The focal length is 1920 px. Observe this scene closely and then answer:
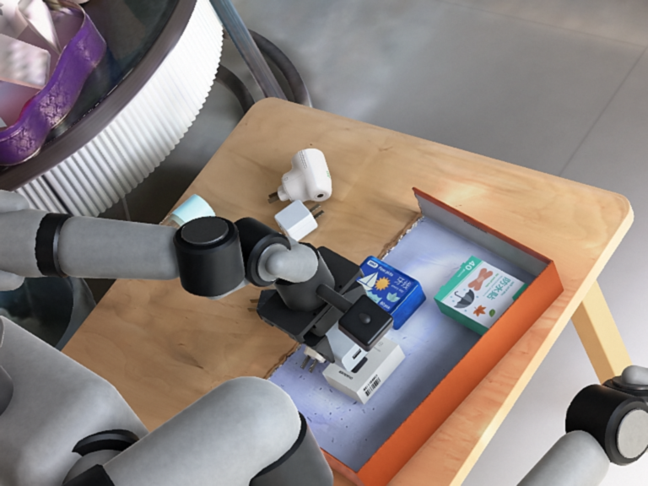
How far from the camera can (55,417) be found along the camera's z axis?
1.500 metres

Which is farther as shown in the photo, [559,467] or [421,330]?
[421,330]

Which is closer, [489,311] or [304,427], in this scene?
[304,427]

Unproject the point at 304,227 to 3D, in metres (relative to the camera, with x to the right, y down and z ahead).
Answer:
(-0.024, -0.019, 2.293)

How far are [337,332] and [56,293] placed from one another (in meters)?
0.715

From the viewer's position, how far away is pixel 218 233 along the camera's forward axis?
1857 mm

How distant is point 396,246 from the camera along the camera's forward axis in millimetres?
2236

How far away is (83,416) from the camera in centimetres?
150.0

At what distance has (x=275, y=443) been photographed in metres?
1.462

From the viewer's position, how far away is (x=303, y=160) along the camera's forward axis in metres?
2.309

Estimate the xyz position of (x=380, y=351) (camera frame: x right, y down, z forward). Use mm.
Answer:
(62, 119, 2112)

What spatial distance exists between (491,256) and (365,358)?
19.0cm

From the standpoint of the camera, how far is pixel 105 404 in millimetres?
1508

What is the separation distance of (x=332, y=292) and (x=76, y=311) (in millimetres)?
658

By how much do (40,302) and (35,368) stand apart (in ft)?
3.819

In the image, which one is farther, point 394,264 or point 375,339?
point 394,264

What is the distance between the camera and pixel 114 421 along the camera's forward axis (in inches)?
59.58
